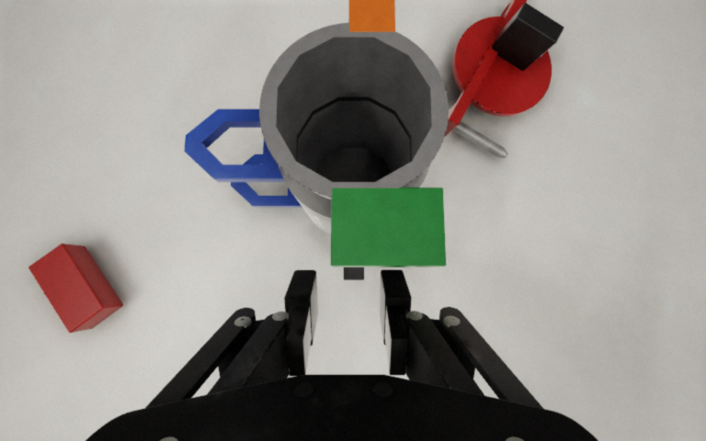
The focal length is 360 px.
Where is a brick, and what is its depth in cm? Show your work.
Position in the image: (63, 274)
Edges: (51, 250), (99, 323)
Size in the image = √((99 - 51)² + (323 - 250)²) = 87 px
True size ≈ 4.2 cm
Depth = focal length × true size / size in the image = 360 × 4.2 / 87 = 17.4 cm
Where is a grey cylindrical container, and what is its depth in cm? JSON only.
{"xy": [364, 178], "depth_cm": 18.8}
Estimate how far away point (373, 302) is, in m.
0.19
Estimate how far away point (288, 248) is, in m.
0.19
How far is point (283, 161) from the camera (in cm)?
9.7
